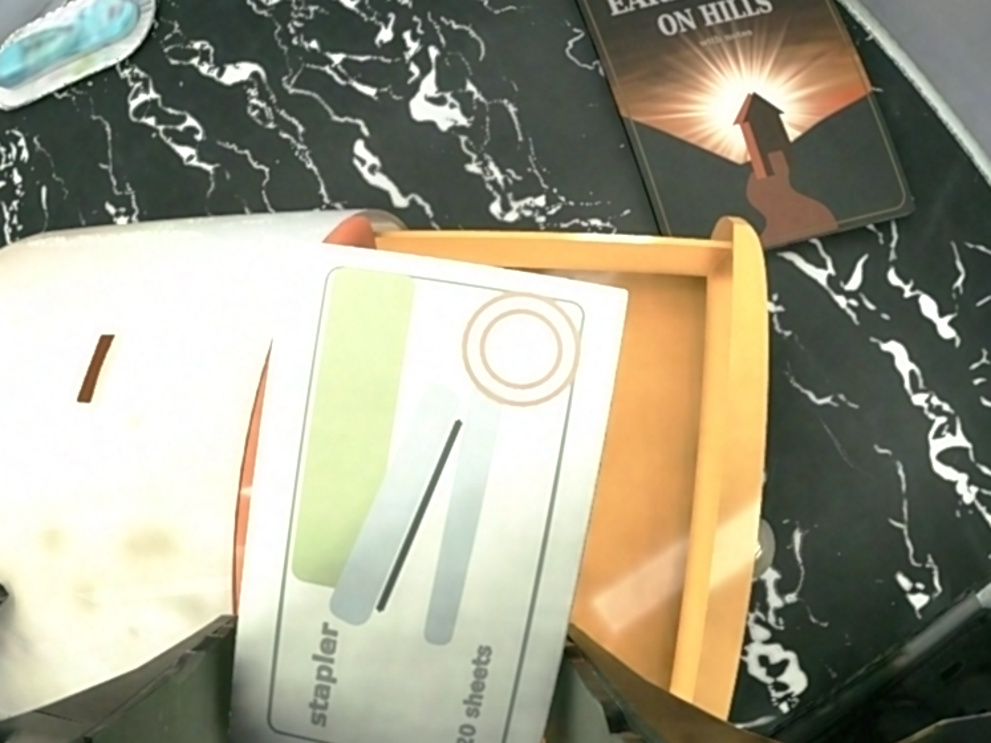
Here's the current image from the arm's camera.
To line the gripper up with the paperback book at (x=727, y=5), it needs to move seventeen centimetres to the right.
Along the gripper's pointing direction, the paperback book at (x=727, y=5) lies ahead of the fingertips by thirty-five centimetres.
